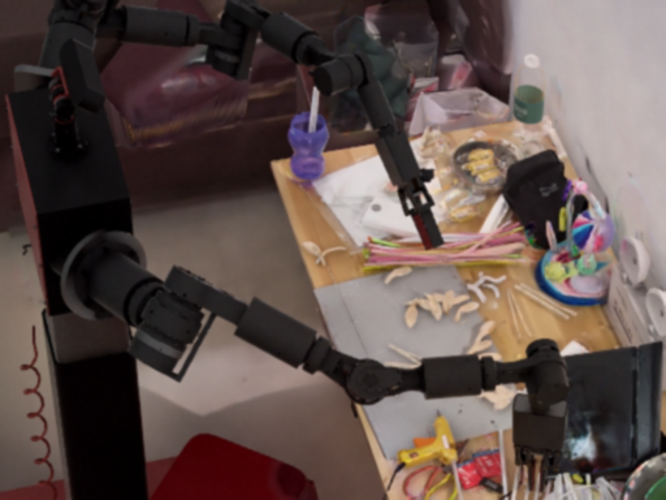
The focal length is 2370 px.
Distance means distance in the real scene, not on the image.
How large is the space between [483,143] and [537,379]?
1056 mm

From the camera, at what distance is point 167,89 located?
5.454m

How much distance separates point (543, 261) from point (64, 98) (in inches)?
44.56

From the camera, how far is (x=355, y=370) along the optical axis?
3890 mm

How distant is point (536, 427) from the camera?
4187 millimetres

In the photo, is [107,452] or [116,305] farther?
[107,452]

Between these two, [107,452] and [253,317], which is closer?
[253,317]

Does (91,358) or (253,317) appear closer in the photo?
(253,317)

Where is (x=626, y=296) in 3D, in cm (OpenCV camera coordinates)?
(56.3, 8.9, 454.7)

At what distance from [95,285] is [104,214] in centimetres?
14.1

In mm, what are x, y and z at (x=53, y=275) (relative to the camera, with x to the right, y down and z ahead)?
(-493, 45, 4187)

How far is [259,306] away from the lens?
393.1cm

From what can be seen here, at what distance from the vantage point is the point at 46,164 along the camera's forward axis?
415.1 cm

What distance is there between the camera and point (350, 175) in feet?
16.135

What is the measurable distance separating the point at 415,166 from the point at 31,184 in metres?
0.757

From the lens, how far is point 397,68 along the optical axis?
5.277 m

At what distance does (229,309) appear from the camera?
3.930m
